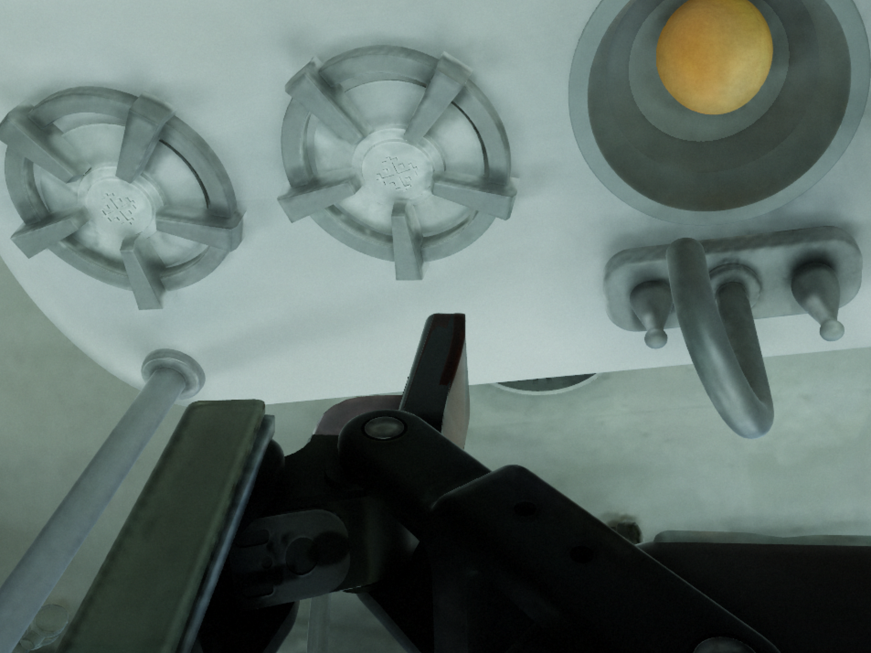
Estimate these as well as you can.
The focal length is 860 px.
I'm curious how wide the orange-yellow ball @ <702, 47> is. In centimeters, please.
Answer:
6.3 centimetres.
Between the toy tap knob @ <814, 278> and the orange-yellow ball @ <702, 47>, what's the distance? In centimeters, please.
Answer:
15.1 centimetres.
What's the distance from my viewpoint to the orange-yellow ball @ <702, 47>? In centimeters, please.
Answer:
45.2 centimetres.
